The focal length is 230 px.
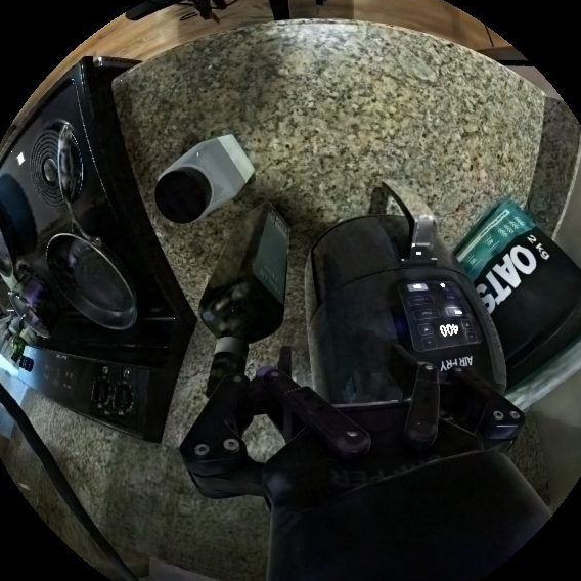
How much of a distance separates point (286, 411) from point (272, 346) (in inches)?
16.91

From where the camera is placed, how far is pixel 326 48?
0.627ft

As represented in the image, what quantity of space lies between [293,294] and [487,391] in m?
0.444

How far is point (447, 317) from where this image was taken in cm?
18.7

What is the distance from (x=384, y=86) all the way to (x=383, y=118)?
5.3 centimetres

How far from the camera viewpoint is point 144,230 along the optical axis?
0.372m

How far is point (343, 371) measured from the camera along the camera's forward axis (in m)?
0.207

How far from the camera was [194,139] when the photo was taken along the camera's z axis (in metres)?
0.289

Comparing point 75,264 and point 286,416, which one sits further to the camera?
point 75,264

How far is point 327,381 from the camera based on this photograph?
223mm

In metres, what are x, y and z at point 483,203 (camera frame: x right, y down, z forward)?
(0.378, -0.179, 0.321)

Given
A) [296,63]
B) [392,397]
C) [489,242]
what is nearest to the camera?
[392,397]

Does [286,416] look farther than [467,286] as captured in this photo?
No

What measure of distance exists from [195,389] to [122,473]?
27.5 cm

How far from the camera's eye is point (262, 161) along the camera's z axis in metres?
0.319

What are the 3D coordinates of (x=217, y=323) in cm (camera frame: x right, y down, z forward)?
(-6.9, 3.1, 20.9)

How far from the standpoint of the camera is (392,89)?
0.733 ft
